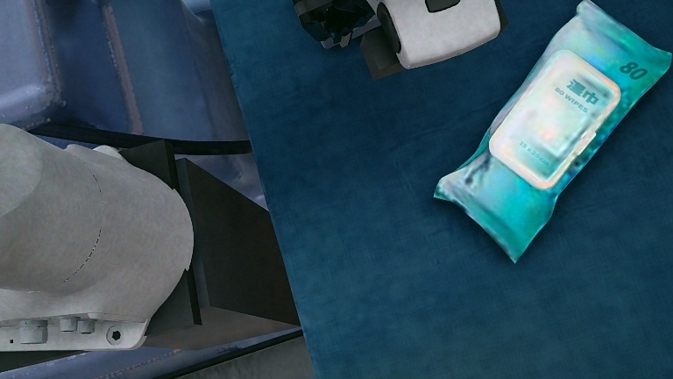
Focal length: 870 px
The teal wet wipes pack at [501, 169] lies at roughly 68.6 cm from the camera.
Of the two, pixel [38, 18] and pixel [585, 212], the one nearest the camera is pixel [585, 212].
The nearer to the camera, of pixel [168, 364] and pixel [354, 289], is pixel [354, 289].
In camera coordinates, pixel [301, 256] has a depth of 75.7 cm.
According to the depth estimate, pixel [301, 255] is 75.7 cm from the camera.
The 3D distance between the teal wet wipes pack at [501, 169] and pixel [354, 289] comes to 16.3 cm.
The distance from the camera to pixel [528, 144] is 68.1 cm.
